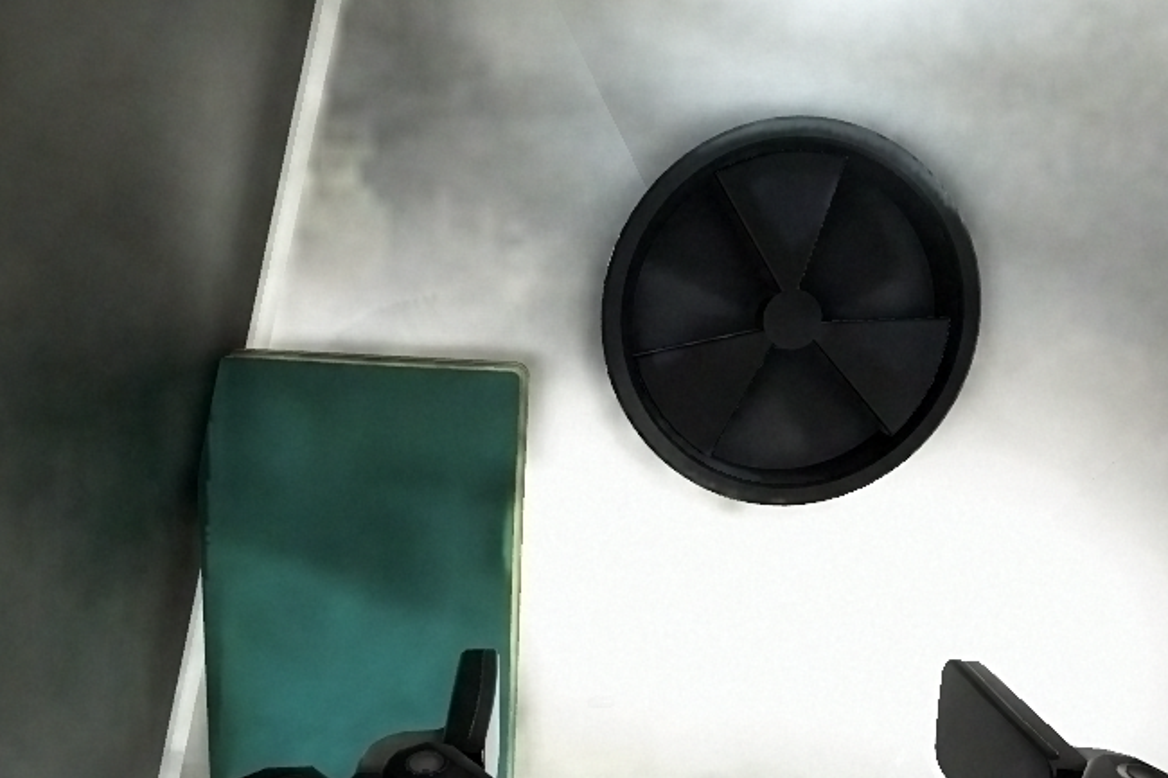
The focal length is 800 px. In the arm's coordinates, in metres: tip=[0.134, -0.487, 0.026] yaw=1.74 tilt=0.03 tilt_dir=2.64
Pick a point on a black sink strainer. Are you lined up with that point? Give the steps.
Black sink strainer: at (782, 340)
Going straight down, the gripper lands at: (677, 600)
Error right in the image ≈ 0.020 m
Error up in the image ≈ 0.069 m
Image right, in the arm's axes = (cos(yaw), sin(yaw)) = (cos(1.74), sin(1.74)) = (-0.168, 0.986)
Image up, in the arm's axes = (-sin(yaw), cos(yaw)) = (-0.986, -0.168)
Move = error right × image right + error up × image up = 0.020 × (-0.168, 0.986) + 0.069 × (-0.986, -0.168) = (-0.071, 0.008) m
New position = tip + move = (0.134, -0.487) + (-0.071, 0.008) = (0.063, -0.479) m
Length of the move = √((-0.071)² + 0.008²) = 0.071 m
Lined up (within 0.02 m)? 0.071 ≥ 0.02, so no
